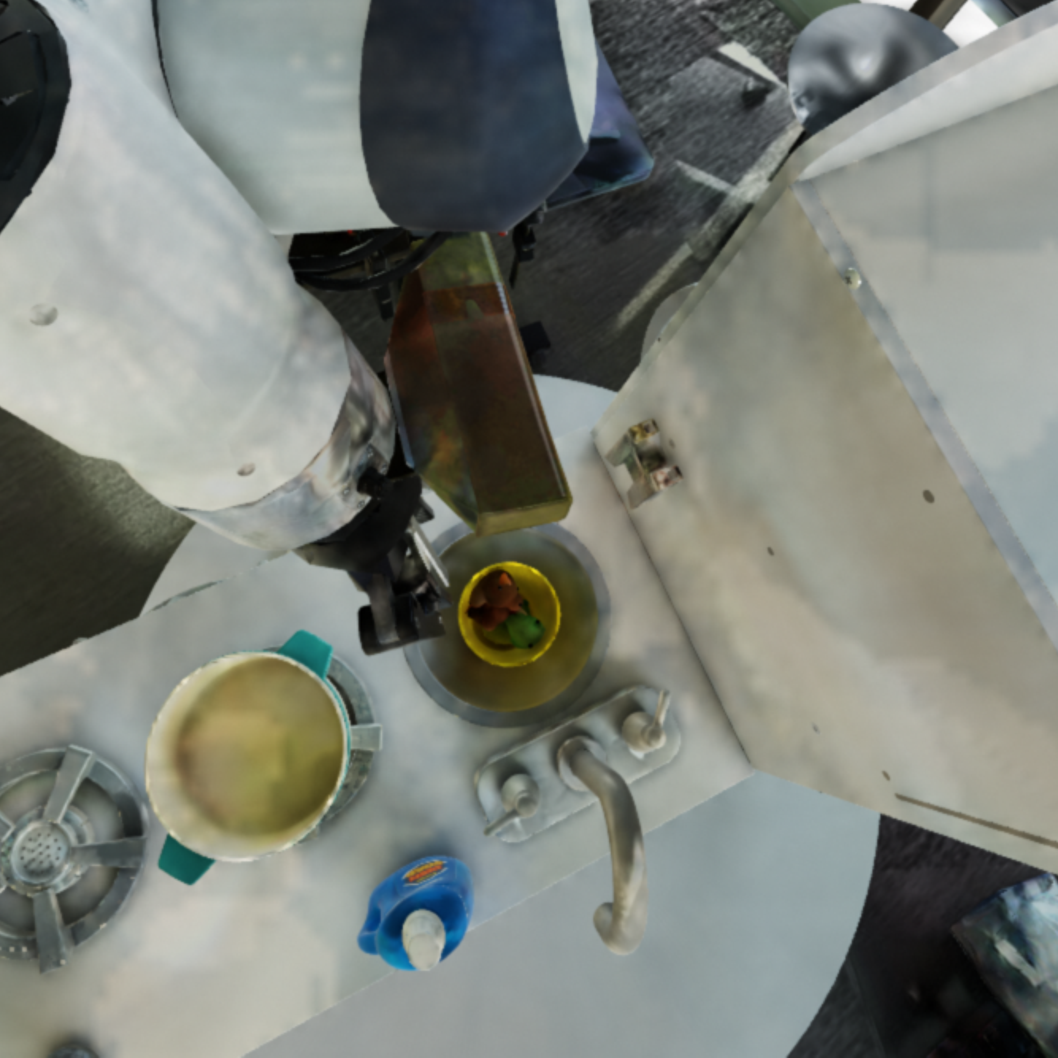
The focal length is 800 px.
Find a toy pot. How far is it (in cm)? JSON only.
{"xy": [238, 765], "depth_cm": 55.0}
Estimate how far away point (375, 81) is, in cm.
21.0
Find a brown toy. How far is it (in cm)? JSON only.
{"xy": [481, 608], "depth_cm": 62.9}
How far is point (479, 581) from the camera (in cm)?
62.0
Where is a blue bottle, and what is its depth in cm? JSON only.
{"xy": [411, 884], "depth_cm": 52.4}
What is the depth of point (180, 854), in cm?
48.6
